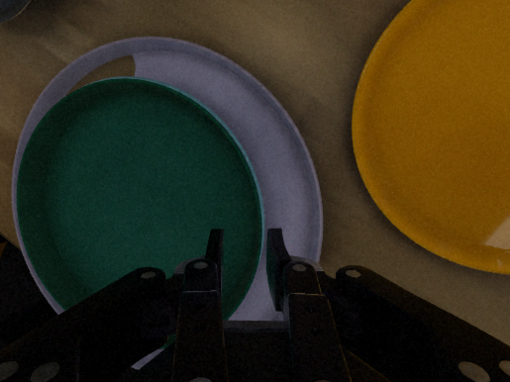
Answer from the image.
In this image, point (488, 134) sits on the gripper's right.
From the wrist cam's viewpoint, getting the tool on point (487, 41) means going up.
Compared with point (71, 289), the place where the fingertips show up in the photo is higher.
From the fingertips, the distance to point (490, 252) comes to 15.1 cm.
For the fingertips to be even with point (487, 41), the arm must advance 3.3 cm.
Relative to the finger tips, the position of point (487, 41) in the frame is higher.
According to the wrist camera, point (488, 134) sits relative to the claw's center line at 5.5 cm up.
